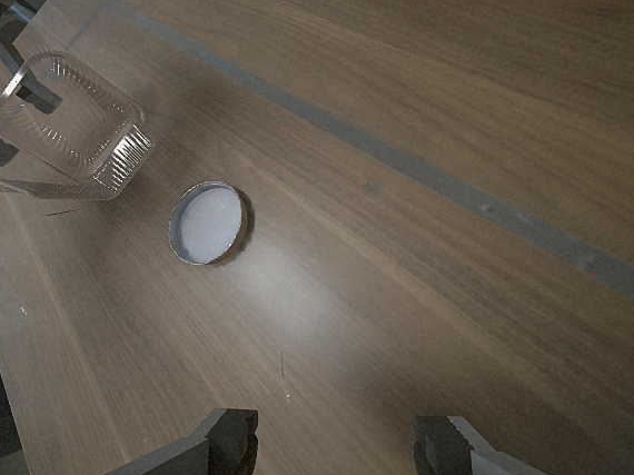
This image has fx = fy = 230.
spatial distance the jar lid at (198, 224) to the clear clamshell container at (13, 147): 14 cm
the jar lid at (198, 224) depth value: 24 cm
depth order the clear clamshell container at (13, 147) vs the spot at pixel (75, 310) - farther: the spot at pixel (75, 310)
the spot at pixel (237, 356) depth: 20 cm
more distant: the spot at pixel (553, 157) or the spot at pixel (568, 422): the spot at pixel (553, 157)
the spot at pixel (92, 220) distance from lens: 29 cm
